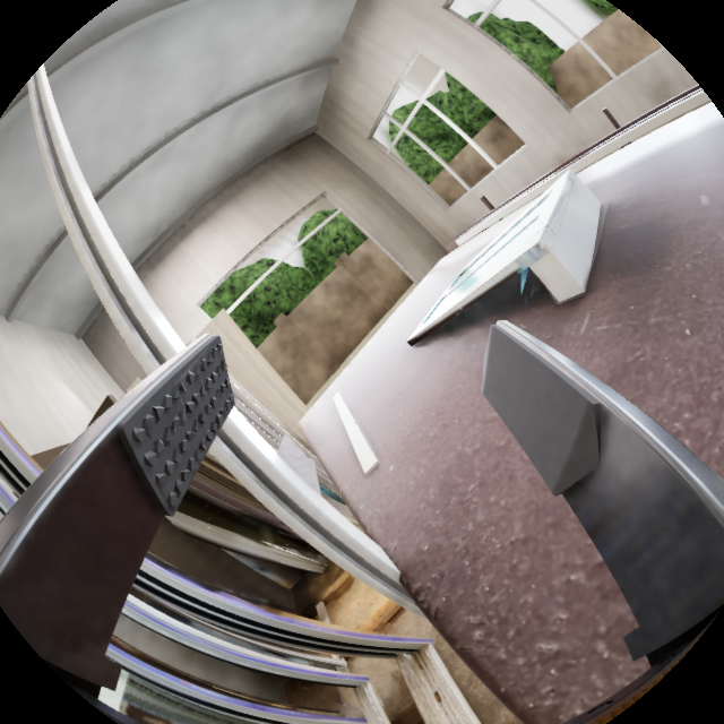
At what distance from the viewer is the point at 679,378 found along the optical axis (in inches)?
5.51

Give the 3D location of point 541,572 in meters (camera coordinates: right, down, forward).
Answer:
(0.122, 0.144, 0.144)

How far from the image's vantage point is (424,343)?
2.371 ft

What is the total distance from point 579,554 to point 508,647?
77 mm

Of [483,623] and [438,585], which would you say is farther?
[438,585]

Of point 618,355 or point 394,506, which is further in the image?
point 394,506

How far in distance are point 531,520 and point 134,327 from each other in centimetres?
35.7

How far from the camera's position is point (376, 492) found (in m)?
0.397

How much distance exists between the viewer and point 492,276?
0.411 m

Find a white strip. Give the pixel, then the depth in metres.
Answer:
(365,457), 0.495 metres

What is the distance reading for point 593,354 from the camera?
24.7 centimetres

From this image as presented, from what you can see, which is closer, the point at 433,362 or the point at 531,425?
the point at 531,425

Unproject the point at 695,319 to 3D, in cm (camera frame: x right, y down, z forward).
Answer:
(29.3, -3.7, 14.4)

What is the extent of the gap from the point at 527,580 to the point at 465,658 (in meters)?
0.073

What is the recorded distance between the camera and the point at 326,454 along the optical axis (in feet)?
2.239

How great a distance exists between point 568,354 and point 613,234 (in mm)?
264

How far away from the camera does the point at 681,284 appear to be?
0.173 m

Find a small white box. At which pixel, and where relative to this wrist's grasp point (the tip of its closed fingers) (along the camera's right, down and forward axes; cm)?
(565, 220), offset (30.4, -21.2, 25.1)

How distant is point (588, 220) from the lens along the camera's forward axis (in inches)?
14.77
